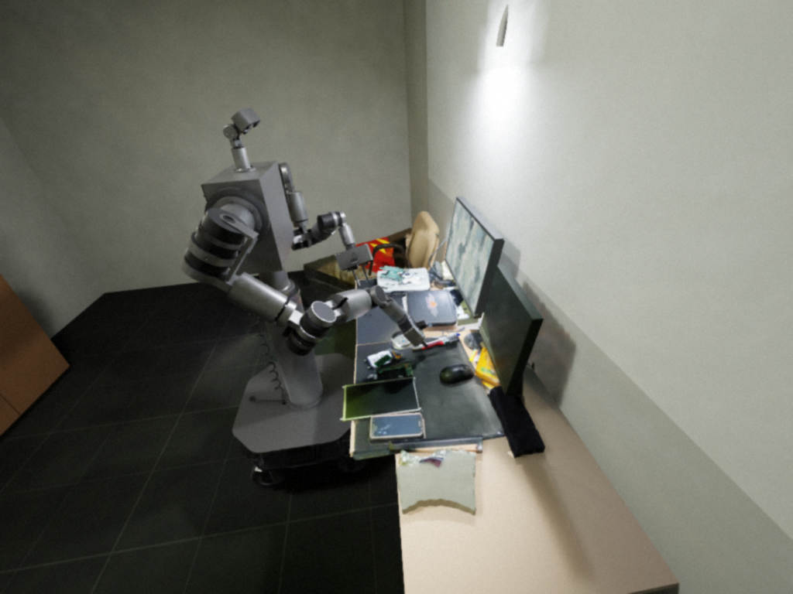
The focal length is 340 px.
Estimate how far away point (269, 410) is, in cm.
158.7
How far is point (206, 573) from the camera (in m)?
1.371
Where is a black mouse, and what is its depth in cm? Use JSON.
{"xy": [458, 373], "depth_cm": 114.7}
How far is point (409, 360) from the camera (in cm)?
126.5
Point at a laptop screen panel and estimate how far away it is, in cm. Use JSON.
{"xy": [369, 404], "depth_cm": 109.0}
